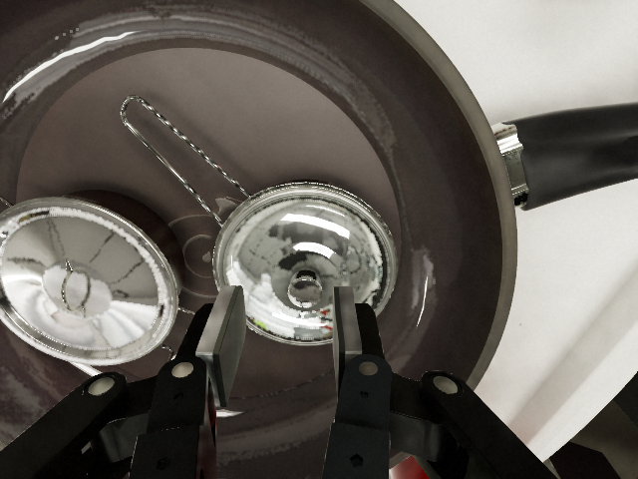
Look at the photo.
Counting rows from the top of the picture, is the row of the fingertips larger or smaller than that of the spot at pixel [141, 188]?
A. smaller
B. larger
B
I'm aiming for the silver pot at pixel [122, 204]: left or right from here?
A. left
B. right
A
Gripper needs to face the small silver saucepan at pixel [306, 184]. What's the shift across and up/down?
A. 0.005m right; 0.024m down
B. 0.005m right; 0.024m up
B
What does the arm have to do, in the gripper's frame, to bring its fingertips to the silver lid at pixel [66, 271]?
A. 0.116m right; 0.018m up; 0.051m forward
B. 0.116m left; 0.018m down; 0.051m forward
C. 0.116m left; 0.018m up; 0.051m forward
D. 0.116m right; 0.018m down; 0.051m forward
B
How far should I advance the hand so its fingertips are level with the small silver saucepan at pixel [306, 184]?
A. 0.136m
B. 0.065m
B
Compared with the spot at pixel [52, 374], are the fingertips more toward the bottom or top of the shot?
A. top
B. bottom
A
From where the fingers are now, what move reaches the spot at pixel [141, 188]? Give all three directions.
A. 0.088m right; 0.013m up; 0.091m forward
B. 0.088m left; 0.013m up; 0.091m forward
B
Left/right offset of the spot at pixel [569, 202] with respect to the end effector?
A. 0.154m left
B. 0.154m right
B
